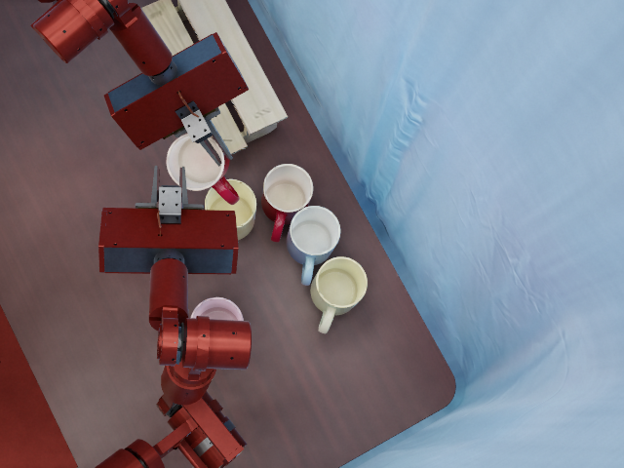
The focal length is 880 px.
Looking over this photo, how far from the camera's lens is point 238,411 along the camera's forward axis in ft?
4.650

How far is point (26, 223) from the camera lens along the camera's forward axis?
1.450 m

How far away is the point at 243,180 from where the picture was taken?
4.921ft

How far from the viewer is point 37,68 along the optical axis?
1.508 metres

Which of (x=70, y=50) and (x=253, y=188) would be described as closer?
(x=70, y=50)

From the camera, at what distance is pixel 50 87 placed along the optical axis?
150.3 centimetres

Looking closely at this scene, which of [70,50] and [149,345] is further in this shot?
[149,345]

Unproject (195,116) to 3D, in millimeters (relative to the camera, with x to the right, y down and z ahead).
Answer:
(-149, -150, 1124)

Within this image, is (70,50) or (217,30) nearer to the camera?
(70,50)

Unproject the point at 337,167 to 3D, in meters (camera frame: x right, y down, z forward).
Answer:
(0.045, -0.116, 1.521)

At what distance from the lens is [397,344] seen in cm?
146.5

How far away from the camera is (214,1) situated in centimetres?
144.7

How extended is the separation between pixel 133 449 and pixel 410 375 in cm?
52.0

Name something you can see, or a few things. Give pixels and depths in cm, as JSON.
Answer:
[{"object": "red mug", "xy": [293, 195], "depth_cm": 149.5}, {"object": "light blue mug", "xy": [309, 249], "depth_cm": 147.7}]

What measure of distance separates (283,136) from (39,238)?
17.34 inches

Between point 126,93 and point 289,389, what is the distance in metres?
0.578

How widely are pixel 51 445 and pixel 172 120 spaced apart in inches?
38.75

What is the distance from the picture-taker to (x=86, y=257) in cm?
144.7
